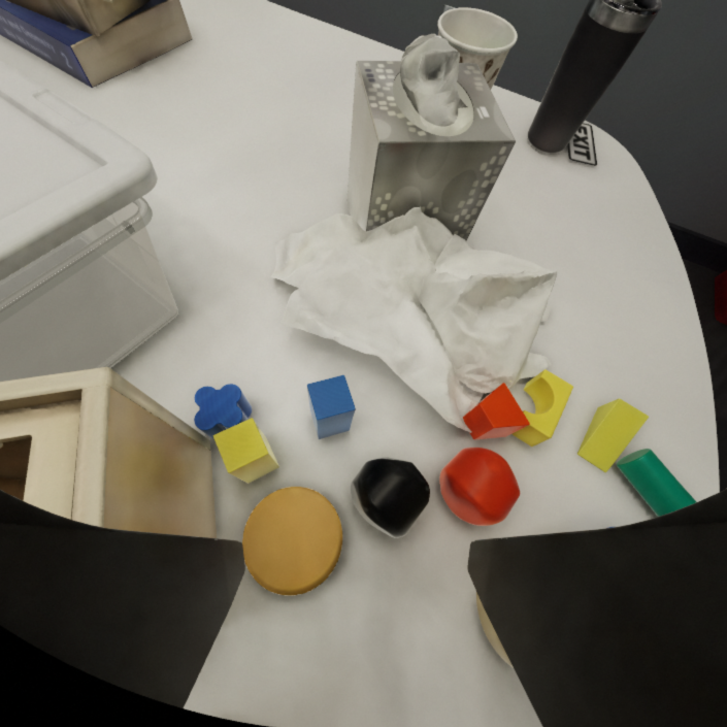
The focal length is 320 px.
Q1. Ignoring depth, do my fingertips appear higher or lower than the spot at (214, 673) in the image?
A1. Higher

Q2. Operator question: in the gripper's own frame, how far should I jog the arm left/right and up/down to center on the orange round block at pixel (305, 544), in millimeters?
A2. Left: 36 millimeters; down: 92 millimeters

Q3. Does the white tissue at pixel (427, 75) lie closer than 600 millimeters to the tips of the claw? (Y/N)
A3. Y

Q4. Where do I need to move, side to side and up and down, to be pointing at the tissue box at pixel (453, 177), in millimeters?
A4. Right: 86 millimeters; up: 185 millimeters

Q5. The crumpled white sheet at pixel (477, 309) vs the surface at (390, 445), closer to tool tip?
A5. The surface at (390, 445)

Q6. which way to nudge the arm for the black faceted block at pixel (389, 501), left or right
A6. Right

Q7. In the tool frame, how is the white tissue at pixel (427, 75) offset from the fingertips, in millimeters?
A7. Right: 59 millimeters; up: 257 millimeters; forward: 232 millimeters

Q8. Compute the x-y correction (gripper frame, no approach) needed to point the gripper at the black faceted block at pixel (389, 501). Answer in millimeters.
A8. Right: 24 millimeters; down: 51 millimeters

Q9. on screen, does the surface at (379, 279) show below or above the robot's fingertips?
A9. Above

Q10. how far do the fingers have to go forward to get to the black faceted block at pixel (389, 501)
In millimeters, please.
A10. 104 millimeters

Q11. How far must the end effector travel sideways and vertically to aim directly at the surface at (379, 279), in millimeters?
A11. Right: 25 millimeters; up: 102 millimeters

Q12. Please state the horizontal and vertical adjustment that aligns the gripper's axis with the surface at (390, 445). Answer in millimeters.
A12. Right: 33 millimeters; down: 43 millimeters

